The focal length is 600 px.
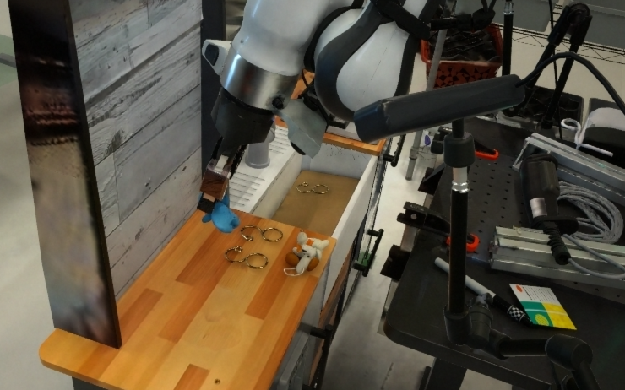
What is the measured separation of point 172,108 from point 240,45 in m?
0.23

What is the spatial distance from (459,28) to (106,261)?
1.540ft

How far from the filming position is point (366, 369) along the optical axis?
1.54 metres

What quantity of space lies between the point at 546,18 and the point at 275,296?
144.0cm

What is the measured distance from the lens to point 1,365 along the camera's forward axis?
4.687 feet

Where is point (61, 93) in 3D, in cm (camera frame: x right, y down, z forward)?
(-24.5, -9.9, 58.8)

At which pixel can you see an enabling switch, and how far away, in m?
[541,194], 0.854 m

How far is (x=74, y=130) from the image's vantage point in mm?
608

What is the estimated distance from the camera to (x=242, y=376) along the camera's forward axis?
0.77m

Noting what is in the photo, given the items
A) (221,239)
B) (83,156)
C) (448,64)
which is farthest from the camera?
(448,64)

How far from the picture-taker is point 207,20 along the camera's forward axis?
2.878 feet

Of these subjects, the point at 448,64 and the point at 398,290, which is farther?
the point at 448,64

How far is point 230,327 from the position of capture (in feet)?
2.75

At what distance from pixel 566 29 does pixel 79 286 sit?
0.86 m

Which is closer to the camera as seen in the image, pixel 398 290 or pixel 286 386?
pixel 398 290

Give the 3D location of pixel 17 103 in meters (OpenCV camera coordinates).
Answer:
(-1.201, -0.373, 2.454)

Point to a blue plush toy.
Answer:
(221, 220)

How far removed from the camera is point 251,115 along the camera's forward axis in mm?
715

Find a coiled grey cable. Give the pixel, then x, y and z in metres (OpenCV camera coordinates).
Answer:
(594, 219), at (0.405, 0.035, 0.871)

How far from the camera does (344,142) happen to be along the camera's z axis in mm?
1307
